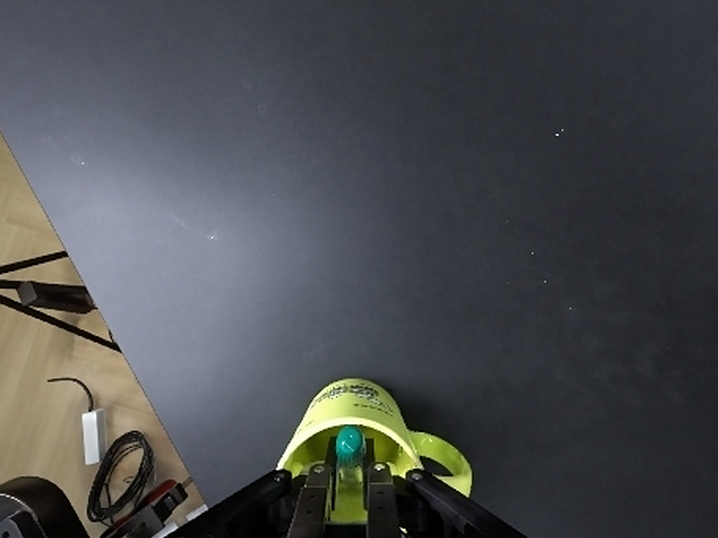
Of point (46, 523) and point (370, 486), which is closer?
point (370, 486)

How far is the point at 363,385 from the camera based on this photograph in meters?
0.230

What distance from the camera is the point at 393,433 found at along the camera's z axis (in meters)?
0.157

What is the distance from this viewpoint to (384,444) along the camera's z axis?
0.238 m

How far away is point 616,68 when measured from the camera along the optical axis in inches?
11.57

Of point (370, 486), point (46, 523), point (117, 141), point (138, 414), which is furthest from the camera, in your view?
point (138, 414)

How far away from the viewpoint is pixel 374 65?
0.968 feet

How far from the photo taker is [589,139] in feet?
0.932

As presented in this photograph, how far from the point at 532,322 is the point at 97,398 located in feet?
4.288

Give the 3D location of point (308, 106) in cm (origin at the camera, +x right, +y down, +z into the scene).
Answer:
(-4.7, -15.0, 29.0)

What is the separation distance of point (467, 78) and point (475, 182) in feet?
0.335

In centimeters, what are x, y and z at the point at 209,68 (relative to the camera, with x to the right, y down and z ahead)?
(-14.2, -18.8, 29.5)

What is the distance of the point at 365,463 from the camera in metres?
0.153

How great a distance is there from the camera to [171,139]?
28.5cm

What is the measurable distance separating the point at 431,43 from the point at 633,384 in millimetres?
363

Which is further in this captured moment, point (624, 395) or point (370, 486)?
point (624, 395)

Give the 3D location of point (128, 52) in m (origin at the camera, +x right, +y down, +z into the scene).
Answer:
(-0.220, -0.204, 0.298)

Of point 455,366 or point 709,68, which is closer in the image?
point 455,366

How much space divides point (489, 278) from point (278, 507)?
0.753 ft

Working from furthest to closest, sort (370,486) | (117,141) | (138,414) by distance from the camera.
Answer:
(138,414) > (117,141) > (370,486)

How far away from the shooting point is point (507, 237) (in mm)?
271

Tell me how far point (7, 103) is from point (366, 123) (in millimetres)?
340

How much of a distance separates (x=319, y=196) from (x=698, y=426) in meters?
0.389
